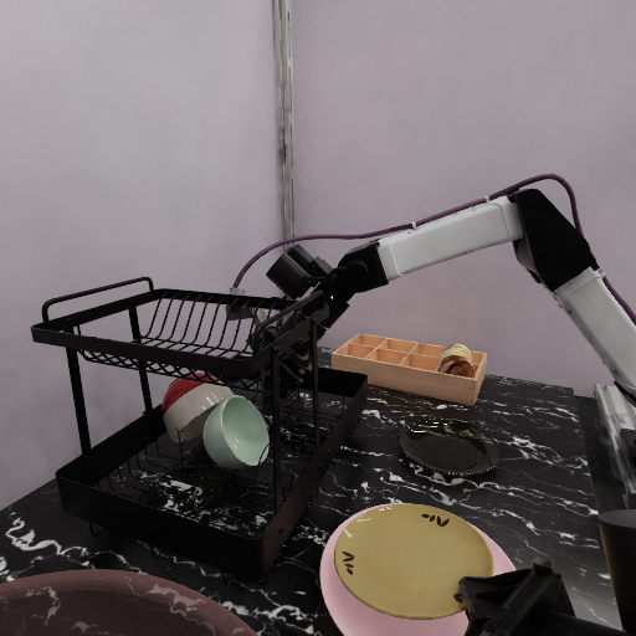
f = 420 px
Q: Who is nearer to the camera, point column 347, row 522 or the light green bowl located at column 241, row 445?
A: point column 347, row 522
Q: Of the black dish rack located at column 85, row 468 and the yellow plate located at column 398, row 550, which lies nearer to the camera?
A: the yellow plate
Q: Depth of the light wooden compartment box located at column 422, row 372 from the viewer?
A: ~84.0 cm
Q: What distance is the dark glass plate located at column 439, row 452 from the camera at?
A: ~66.1 cm
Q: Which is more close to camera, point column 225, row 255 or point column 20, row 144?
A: point column 20, row 144
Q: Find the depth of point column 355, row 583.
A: ~39.5 cm
